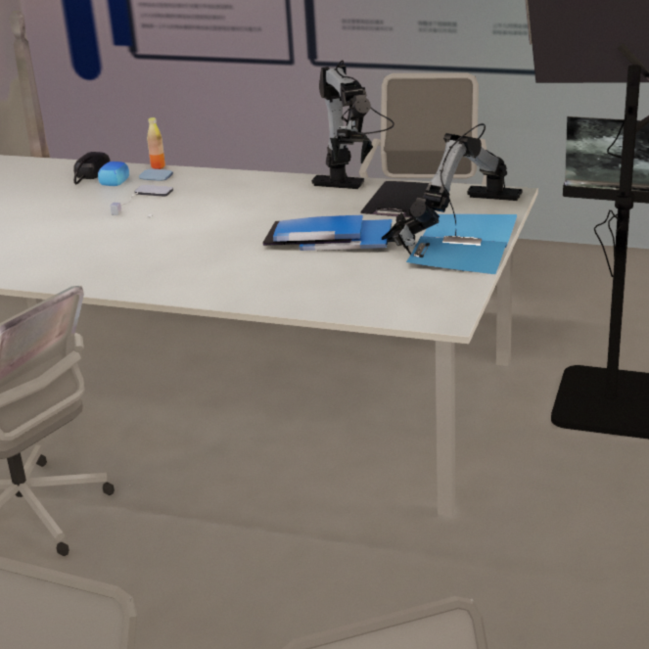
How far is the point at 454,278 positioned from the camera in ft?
13.205

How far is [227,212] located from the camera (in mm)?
4610

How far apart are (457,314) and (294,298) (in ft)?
1.771

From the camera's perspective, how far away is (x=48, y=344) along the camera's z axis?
3.854 meters

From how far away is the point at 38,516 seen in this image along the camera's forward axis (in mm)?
4062

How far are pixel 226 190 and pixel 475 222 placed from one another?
40.55 inches

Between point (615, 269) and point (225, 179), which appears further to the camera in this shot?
point (225, 179)

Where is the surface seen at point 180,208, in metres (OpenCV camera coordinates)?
(-0.548, -0.440, 4.669)

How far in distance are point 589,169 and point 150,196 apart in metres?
1.692

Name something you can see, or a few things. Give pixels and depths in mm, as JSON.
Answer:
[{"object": "screen stand", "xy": [641, 46], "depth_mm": 4117}, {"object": "blue folder", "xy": [337, 228], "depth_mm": 4307}]

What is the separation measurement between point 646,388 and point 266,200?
5.317 ft

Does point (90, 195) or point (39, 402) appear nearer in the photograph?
point (39, 402)

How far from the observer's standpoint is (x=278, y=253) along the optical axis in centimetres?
427.3

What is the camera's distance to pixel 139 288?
4090 millimetres

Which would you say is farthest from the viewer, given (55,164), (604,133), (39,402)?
(55,164)

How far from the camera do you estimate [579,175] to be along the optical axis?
14.130 ft

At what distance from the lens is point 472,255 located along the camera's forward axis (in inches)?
163.20

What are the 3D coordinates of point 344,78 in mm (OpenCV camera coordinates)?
(71, -890, 4440)
